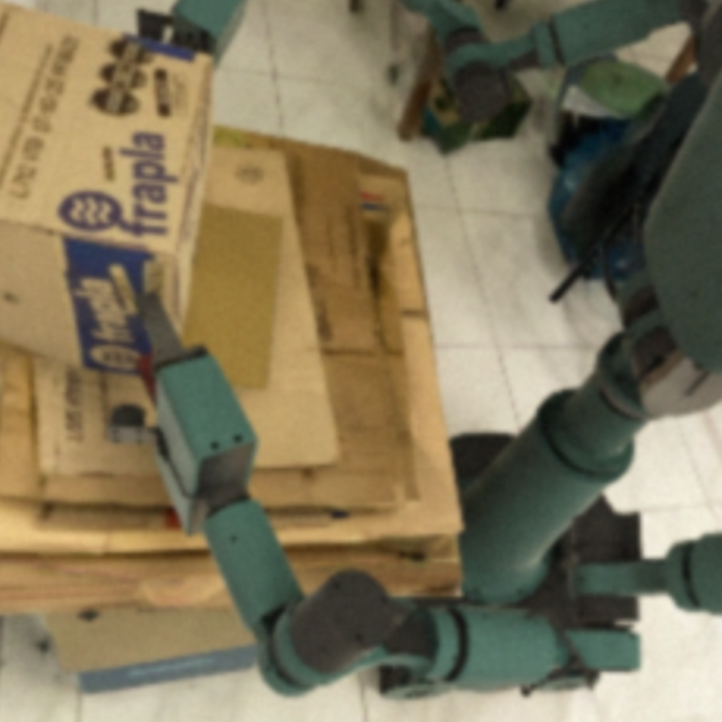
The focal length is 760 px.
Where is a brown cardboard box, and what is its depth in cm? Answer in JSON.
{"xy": [29, 196], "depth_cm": 54.6}
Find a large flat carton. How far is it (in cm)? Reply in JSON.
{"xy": [437, 494], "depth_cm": 86.2}
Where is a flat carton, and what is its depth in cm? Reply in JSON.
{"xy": [340, 324], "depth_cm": 87.4}
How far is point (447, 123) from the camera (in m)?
2.329
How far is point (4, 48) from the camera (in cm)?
60.3
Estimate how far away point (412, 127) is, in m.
2.317
